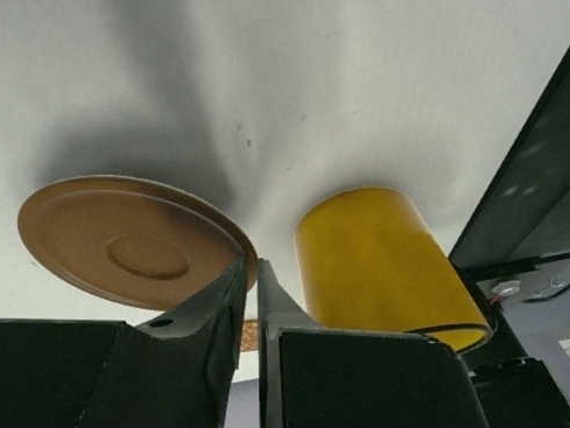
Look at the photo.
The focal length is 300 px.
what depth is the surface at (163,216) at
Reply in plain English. I'd say 0.124 meters.
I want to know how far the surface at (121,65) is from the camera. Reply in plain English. Somewhere near 0.107 meters.
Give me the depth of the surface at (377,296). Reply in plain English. The camera is 0.139 meters from the surface at (377,296).
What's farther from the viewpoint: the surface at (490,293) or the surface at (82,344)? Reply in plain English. The surface at (490,293) is more distant.
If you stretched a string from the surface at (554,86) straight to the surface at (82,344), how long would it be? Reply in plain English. My estimate is 0.206 meters.
